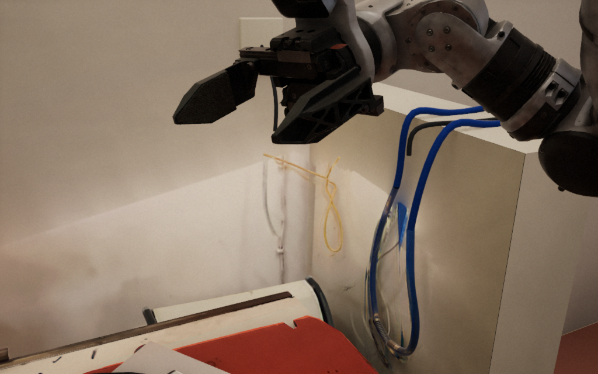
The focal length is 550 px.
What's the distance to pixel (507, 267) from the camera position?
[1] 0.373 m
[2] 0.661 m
[2]
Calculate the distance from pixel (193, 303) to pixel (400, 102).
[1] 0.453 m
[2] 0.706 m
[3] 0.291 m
[1]
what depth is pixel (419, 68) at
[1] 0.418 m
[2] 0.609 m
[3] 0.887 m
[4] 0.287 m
[1]
